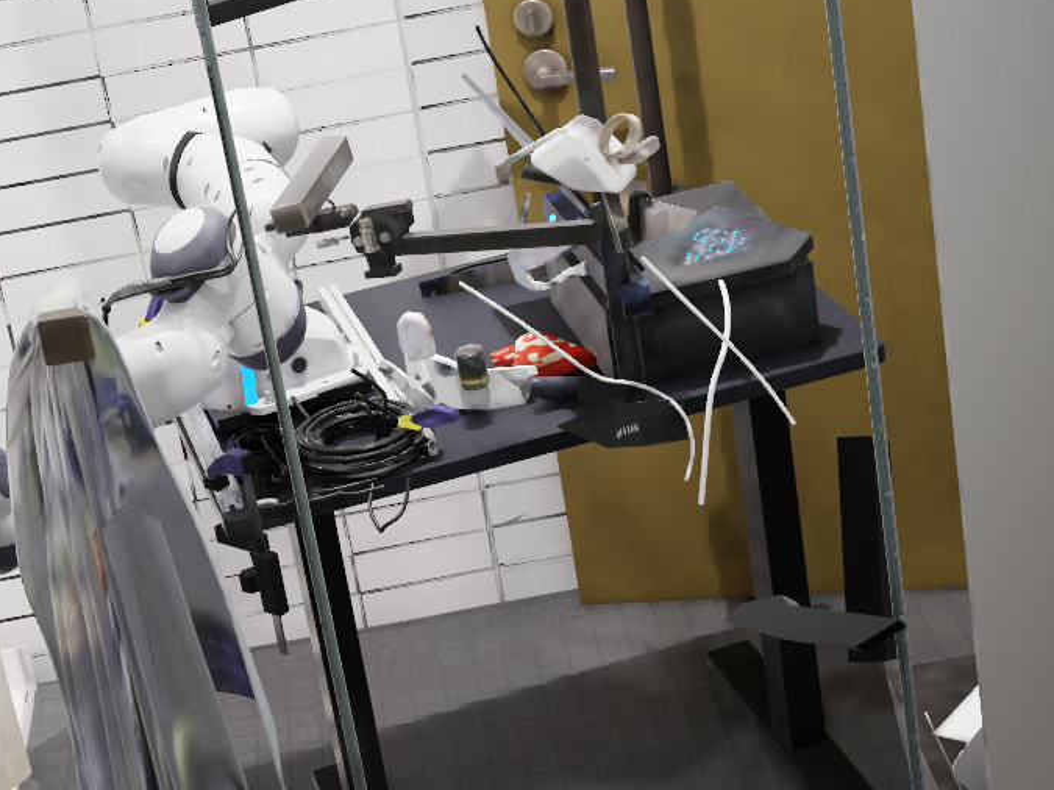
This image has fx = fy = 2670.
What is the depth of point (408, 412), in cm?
328.1
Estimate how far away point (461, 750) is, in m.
4.108
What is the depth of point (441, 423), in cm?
315.5
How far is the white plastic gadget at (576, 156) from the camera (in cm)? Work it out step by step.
Real size ≈ 8.3 cm
Opposite edges: (568, 187), (587, 117)
Apparent size = sqrt((587 - 568)^2 + (187 - 117)^2) = 73 px
Distance from the camera = focal length * real size / apparent size = 2670 * 8.3 / 73 = 303.6 cm
